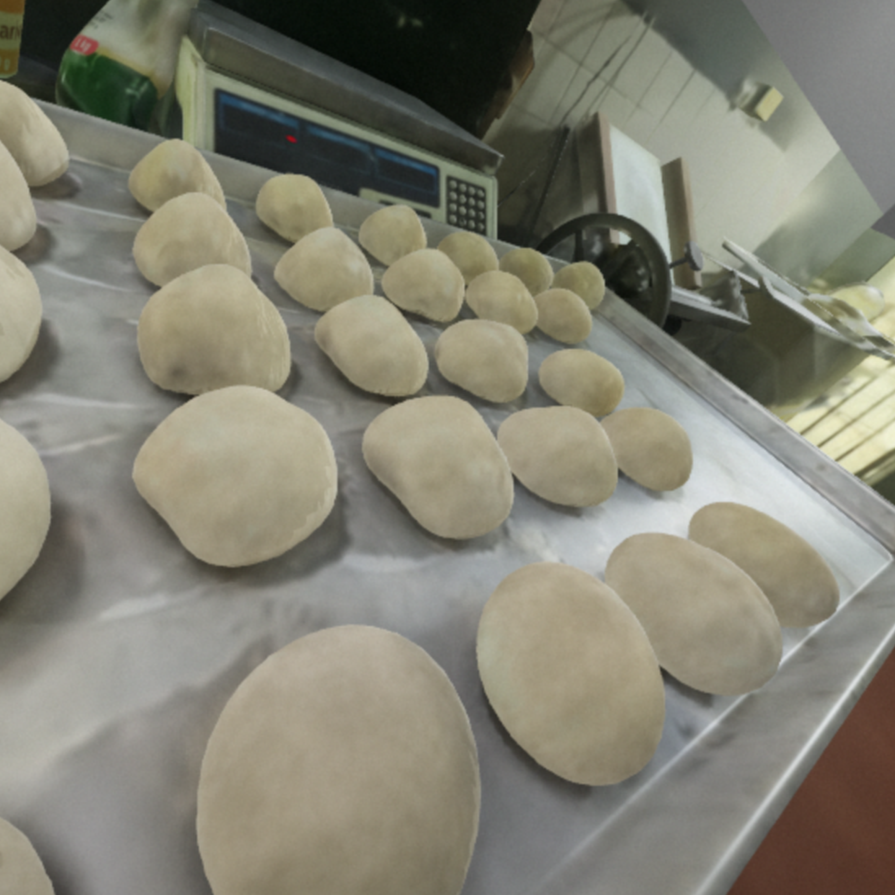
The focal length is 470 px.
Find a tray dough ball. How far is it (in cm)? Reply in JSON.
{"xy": [351, 793], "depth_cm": 8.8}
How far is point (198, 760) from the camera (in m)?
0.113
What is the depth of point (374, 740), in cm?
9.3
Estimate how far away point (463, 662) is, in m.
0.160
